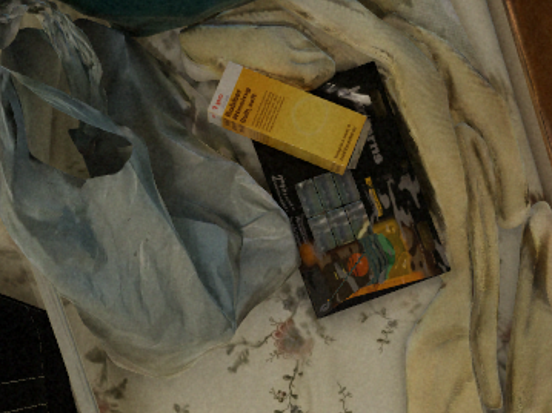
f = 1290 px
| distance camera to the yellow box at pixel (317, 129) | 1.102m |
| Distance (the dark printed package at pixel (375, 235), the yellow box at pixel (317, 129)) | 0.108m |
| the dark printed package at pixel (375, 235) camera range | 1.129m |
